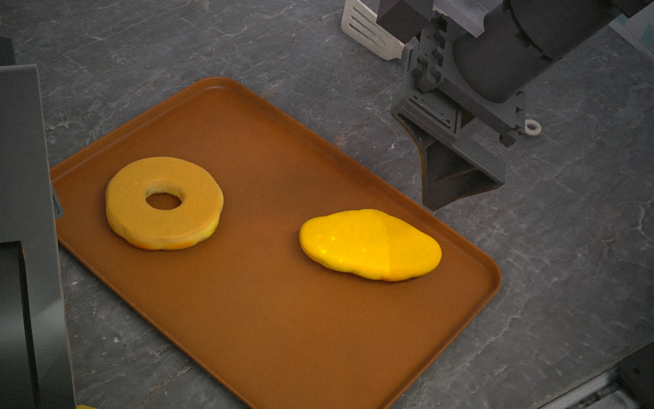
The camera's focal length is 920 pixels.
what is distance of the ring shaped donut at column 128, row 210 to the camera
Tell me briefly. 811 mm.
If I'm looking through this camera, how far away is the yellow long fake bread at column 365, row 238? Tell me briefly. It's about 807 mm away.
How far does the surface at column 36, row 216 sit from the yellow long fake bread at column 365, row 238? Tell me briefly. Looks like 533 mm.
